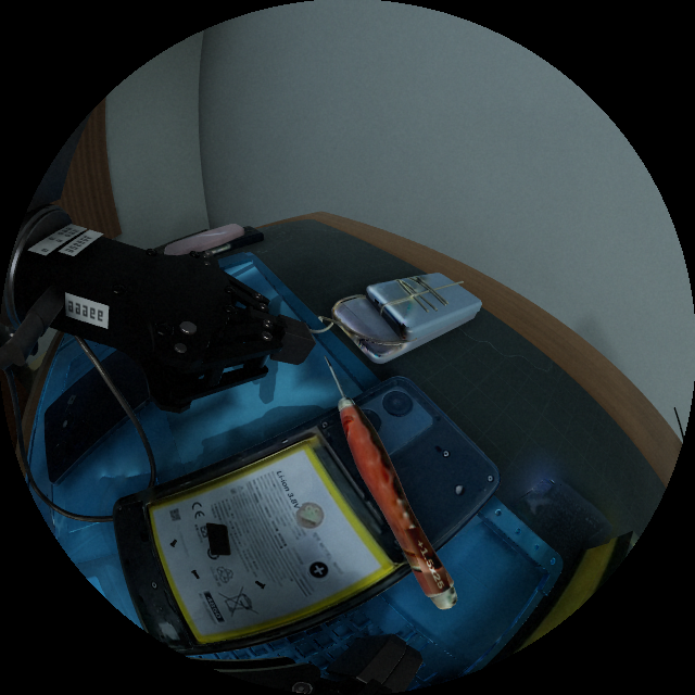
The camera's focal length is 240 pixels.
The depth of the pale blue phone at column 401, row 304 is 6 inches.
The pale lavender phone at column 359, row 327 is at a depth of 6 inches.
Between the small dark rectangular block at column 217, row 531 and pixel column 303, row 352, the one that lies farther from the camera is pixel column 303, row 352.
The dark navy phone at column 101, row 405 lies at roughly 4 inches from the camera.
